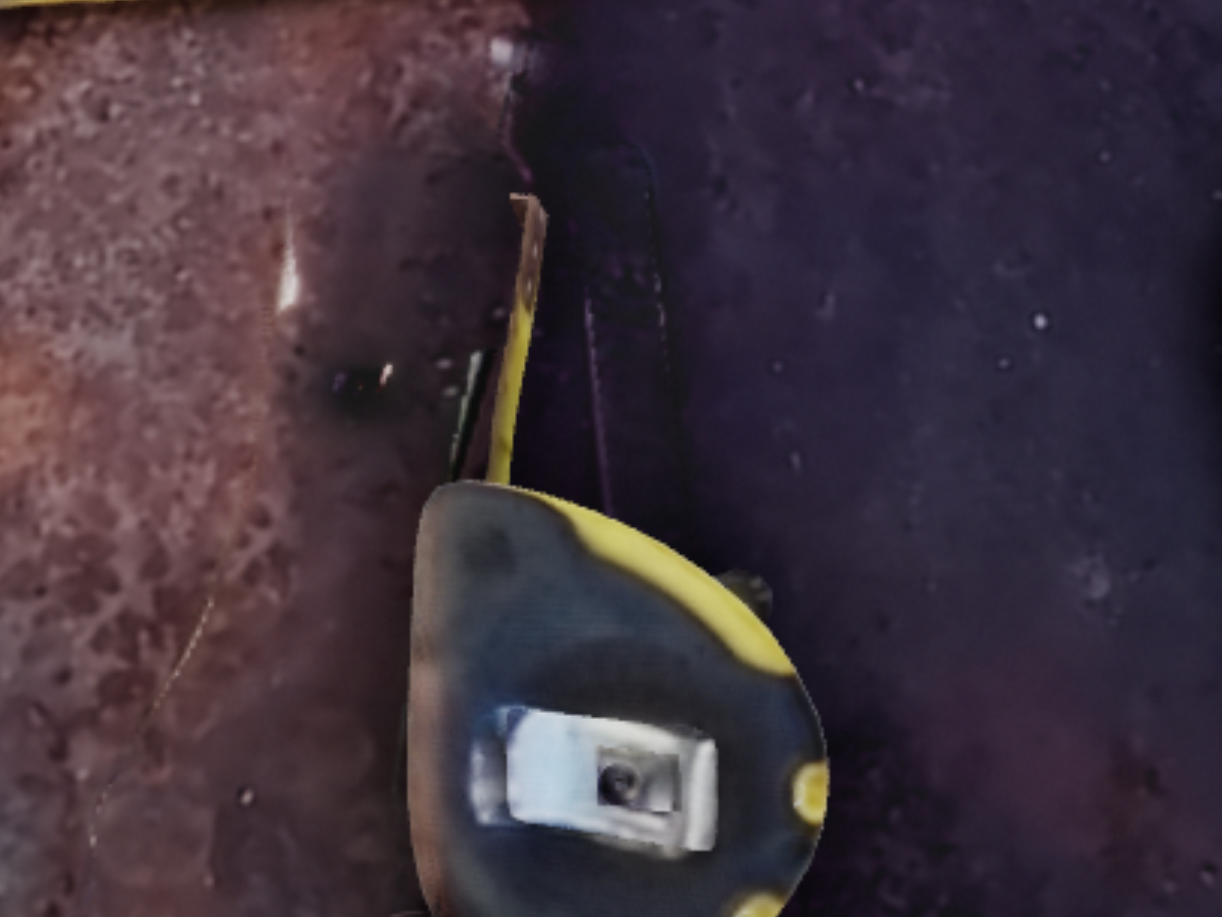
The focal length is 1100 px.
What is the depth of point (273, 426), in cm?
21.4
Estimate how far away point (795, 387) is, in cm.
21.4
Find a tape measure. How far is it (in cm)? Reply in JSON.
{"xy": [629, 837], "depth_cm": 16.6}
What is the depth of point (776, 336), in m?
0.216
